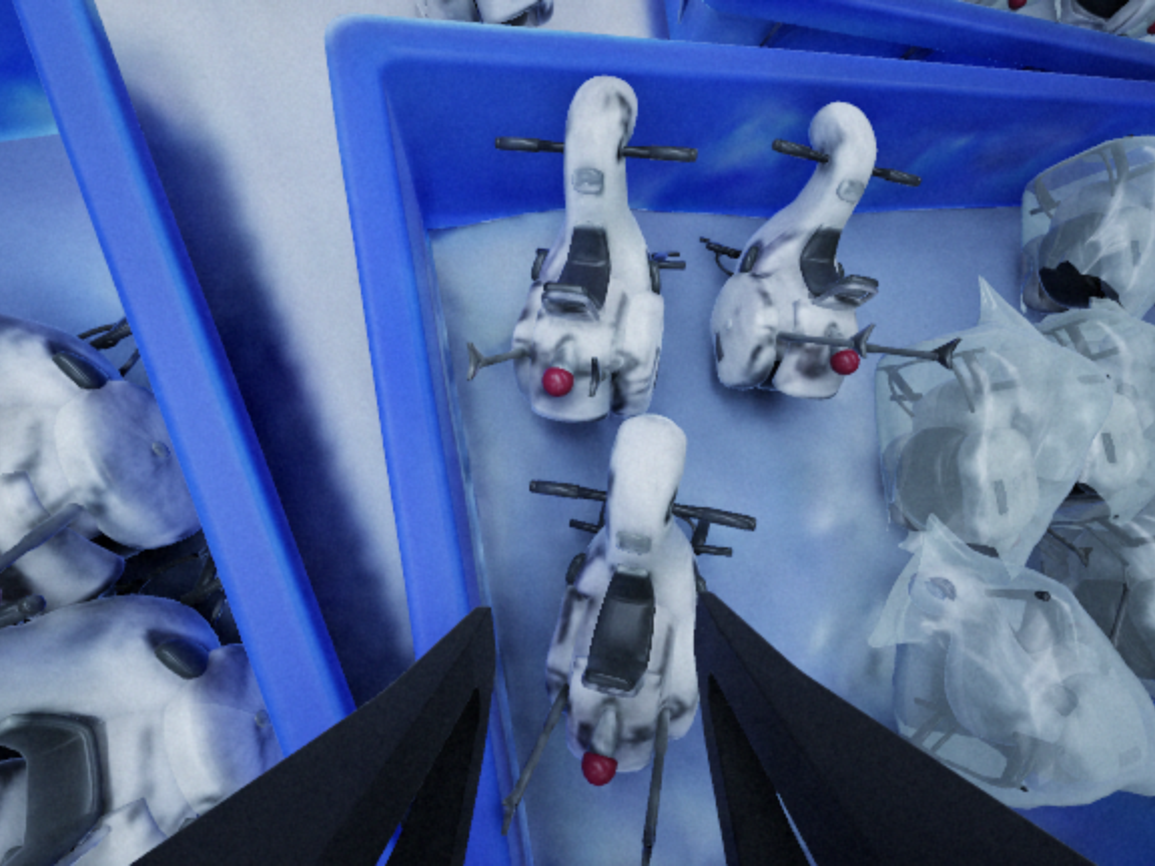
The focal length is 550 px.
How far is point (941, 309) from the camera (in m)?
0.351
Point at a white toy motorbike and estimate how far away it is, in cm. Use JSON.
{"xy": [604, 313], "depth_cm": 21.1}
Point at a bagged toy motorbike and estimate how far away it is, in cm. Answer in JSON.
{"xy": [1111, 213], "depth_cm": 31.7}
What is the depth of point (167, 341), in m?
0.152
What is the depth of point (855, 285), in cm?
22.0
